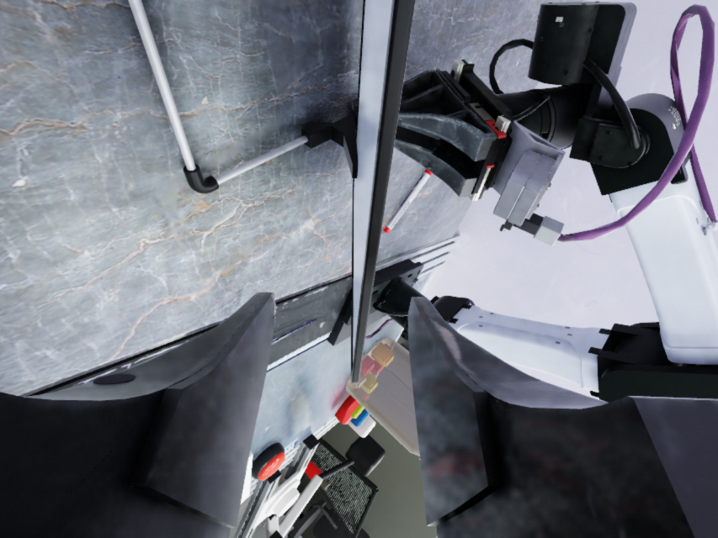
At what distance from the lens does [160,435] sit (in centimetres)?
6.4

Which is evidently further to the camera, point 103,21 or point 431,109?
point 431,109

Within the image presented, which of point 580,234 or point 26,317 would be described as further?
point 580,234

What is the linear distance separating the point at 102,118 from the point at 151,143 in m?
0.030

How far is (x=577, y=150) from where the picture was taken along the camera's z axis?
0.328m

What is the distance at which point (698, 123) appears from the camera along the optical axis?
0.737 feet

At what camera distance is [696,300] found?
1.089 feet

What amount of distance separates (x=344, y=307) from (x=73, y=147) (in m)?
0.433

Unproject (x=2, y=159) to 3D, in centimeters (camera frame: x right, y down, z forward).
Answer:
(-16.9, -5.2, 19.4)

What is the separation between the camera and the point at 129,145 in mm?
232

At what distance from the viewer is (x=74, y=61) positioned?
191 millimetres

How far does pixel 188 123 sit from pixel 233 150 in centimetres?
4.1

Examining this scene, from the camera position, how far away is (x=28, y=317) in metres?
0.250

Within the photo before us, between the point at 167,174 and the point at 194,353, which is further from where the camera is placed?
the point at 167,174

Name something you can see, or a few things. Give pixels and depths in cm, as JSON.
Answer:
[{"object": "whiteboard stand", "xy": [332, 131], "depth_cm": 32.9}, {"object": "red button", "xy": [268, 458], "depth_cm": 72.6}]

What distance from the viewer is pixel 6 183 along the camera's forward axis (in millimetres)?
200

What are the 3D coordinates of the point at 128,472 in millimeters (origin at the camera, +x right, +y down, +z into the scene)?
(-34, 30, 59)
